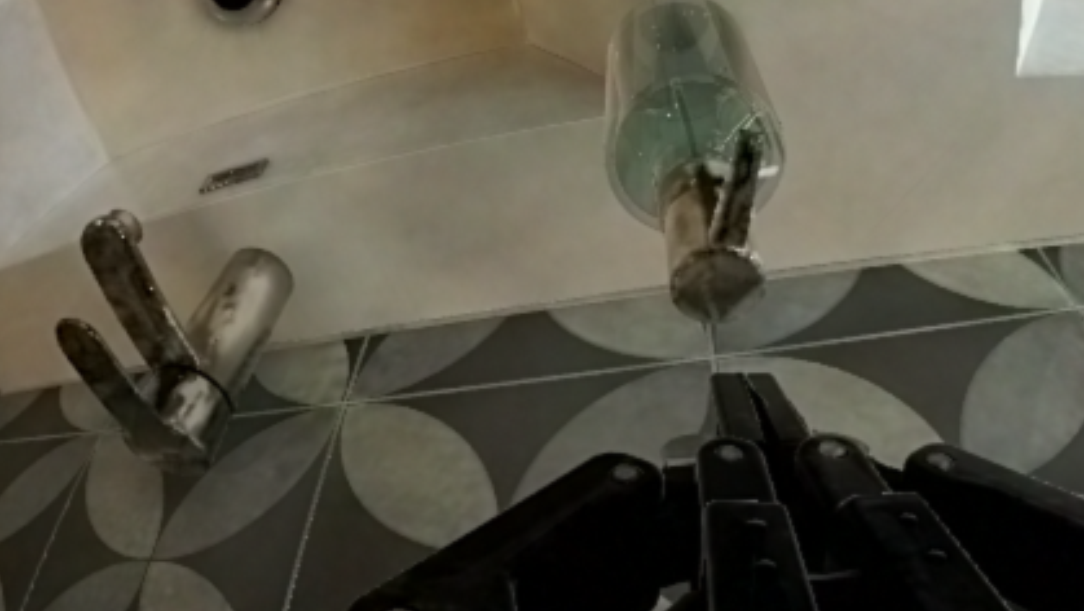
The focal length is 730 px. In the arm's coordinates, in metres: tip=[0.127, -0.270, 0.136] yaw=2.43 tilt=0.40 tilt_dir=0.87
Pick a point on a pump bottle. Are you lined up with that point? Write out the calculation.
Pump bottle: pixel (653, 89)
Going straight down, the gripper lands at: (716, 279)
Error right in the image ≈ -0.016 m
Error up in the image ≈ 0.022 m
Image right, in the arm's axes = (cos(yaw), sin(yaw)) = (cos(2.43), sin(2.43)) = (-0.757, 0.653)
Image up, in the arm's axes = (-sin(yaw), cos(yaw)) = (-0.653, -0.757)
Move = error right × image right + error up × image up = -0.016 × (-0.757, 0.653) + 0.022 × (-0.653, -0.757) = (-0.002, -0.027) m
Target = tip + move = (0.127, -0.270) + (-0.002, -0.027) = (0.125, -0.297) m
Length of the move = √((-0.002)² + (-0.027)²) = 0.027 m
Lined up (within 0.02 m)? 0.027 ≥ 0.02, so no
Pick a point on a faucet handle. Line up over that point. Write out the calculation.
Faucet handle: pixel (156, 428)
Going straight down, the gripper lands at: (716, 279)
Error right in the image ≈ -0.257 m
Error up in the image ≈ -0.123 m
Image right, in the arm's axes = (cos(yaw), sin(yaw)) = (cos(2.43), sin(2.43)) = (-0.757, 0.653)
Image up, in the arm's axes = (-sin(yaw), cos(yaw)) = (-0.653, -0.757)
Move = error right × image right + error up × image up = -0.257 × (-0.757, 0.653) + (-0.123) × (-0.653, -0.757) = (0.275, -0.075) m
Target = tip + move = (0.127, -0.270) + (0.275, -0.075) = (0.402, -0.345) m
Length of the move = √(0.275² + (-0.075)²) = 0.285 m
Already lined up (within 0.02 m)? 0.285 ≥ 0.02, so no
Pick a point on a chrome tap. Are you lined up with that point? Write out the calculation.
Chrome tap: pixel (239, 293)
Going straight down, the gripper lands at: (716, 279)
Error right in the image ≈ -0.250 m
Error up in the image ≈ -0.125 m
Image right, in the arm's axes = (cos(yaw), sin(yaw)) = (cos(2.43), sin(2.43)) = (-0.757, 0.653)
Image up, in the arm's axes = (-sin(yaw), cos(yaw)) = (-0.653, -0.757)
Move = error right × image right + error up × image up = -0.250 × (-0.757, 0.653) + (-0.125) × (-0.653, -0.757) = (0.271, -0.069) m
Target = tip + move = (0.127, -0.270) + (0.271, -0.069) = (0.398, -0.339) m
Length of the move = √(0.271² + (-0.069)²) = 0.280 m
Lined up (within 0.02 m)? 0.280 ≥ 0.02, so no
